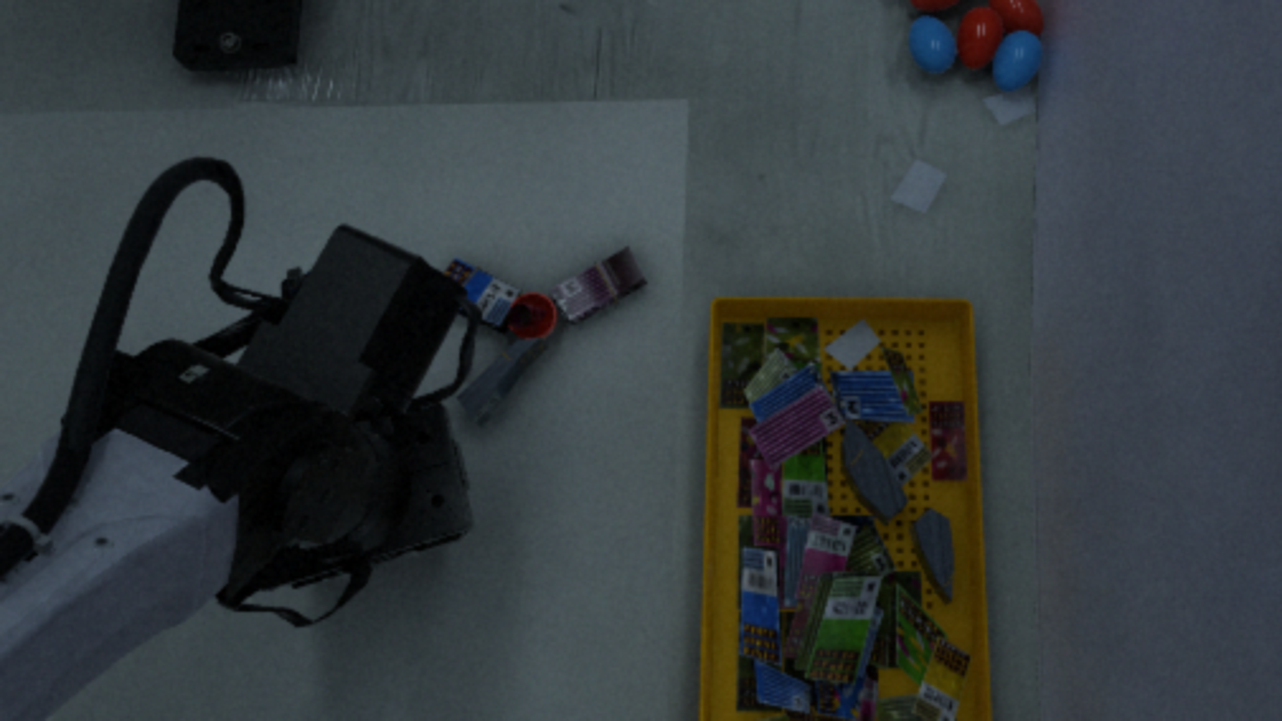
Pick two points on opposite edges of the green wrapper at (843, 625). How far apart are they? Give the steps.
Real size: about 5.4 cm
Opposite edges: (830, 680), (856, 576)
Apparent size = sqrt((856 - 830)^2 + (680 - 576)^2) = 107 px
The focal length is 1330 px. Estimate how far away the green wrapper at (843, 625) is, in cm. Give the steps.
Depth = focal length * real size / apparent size = 1330 * 5.4 / 107 = 67.1 cm
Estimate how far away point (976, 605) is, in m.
0.701
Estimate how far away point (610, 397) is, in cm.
75.8
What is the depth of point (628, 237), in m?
0.792
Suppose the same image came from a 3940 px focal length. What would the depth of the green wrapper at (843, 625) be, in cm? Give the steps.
Depth = focal length * real size / apparent size = 3940 * 5.4 / 107 = 198.8 cm
